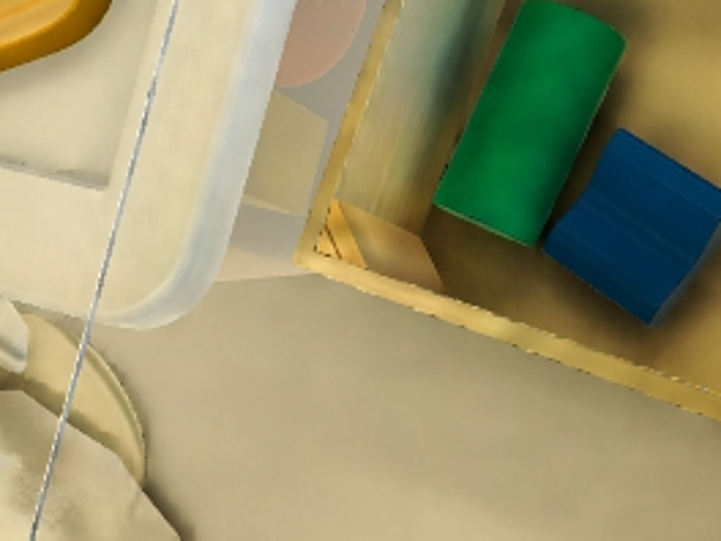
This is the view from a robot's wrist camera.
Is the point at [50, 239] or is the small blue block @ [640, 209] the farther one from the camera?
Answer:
small blue block @ [640, 209]
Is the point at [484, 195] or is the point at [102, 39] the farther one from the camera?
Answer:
point at [484, 195]
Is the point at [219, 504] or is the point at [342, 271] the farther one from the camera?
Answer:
point at [219, 504]
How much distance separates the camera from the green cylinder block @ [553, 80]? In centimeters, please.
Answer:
25.6
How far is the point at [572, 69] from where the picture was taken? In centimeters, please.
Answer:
25.6
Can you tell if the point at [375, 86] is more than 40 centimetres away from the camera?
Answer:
No
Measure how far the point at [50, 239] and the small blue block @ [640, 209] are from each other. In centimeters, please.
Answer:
14.0
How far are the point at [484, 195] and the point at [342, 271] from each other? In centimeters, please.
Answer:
4.4
